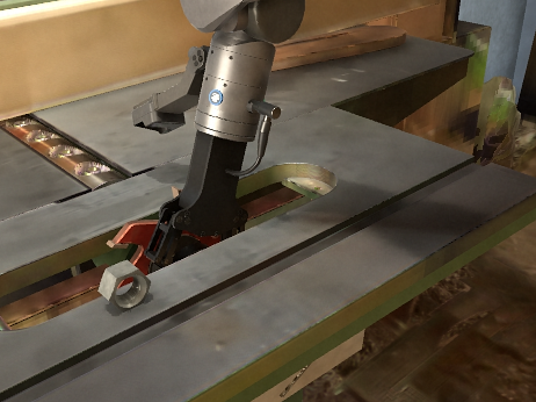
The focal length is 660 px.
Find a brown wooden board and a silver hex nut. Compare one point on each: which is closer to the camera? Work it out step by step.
Brown wooden board: at (324, 45), depth ≈ 108.4 cm
Silver hex nut: at (142, 282), depth ≈ 52.3 cm
Comparison: 52.3 < 108.4
Closer: silver hex nut
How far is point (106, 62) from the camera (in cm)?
94.9
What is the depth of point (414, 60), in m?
1.061
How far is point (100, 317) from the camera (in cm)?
51.6
